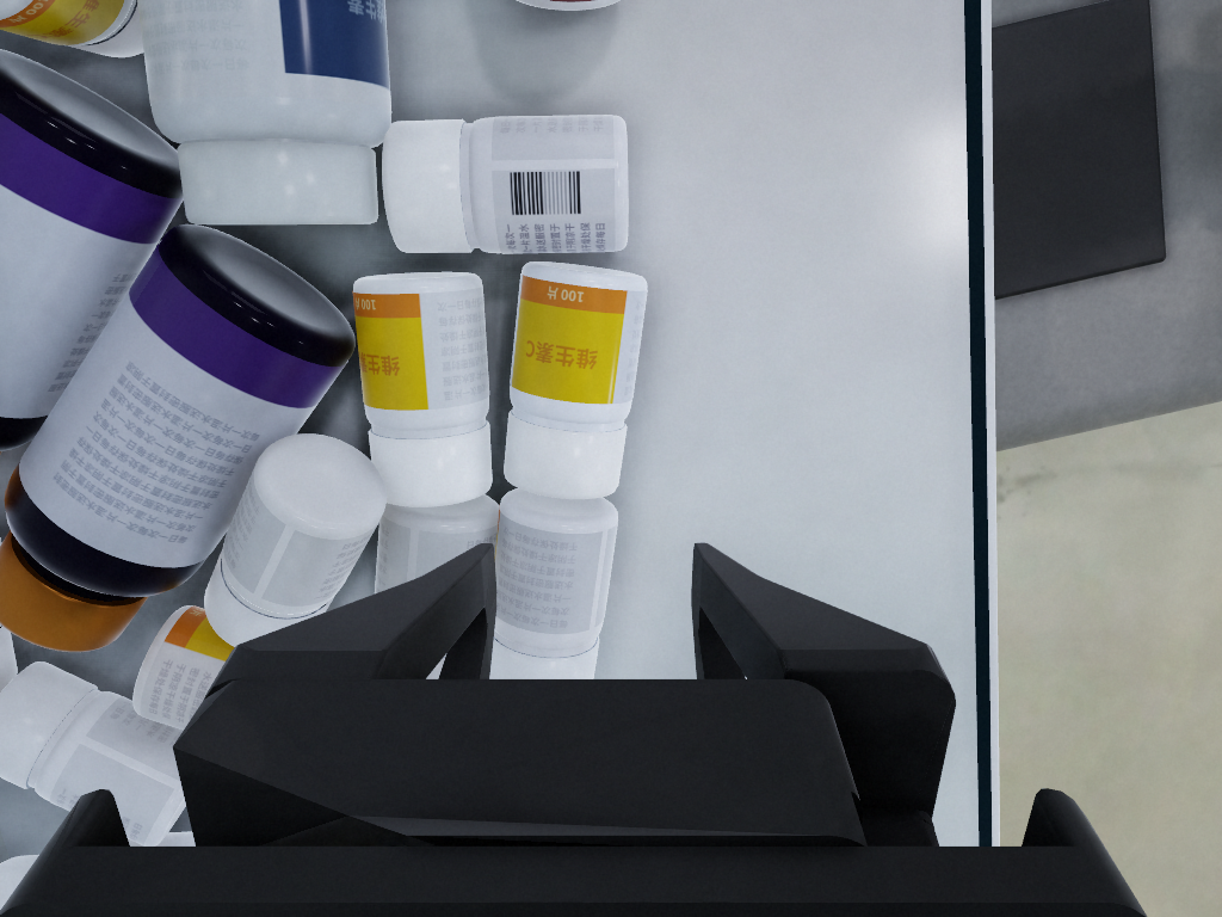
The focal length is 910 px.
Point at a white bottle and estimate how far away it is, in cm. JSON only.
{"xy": [604, 321], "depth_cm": 20.6}
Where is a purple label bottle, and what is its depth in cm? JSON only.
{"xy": [140, 419], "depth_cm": 19.2}
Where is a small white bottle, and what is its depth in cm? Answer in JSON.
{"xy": [315, 551], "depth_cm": 20.3}
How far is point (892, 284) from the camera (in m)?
0.233
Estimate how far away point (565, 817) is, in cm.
8.7
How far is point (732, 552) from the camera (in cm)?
25.1
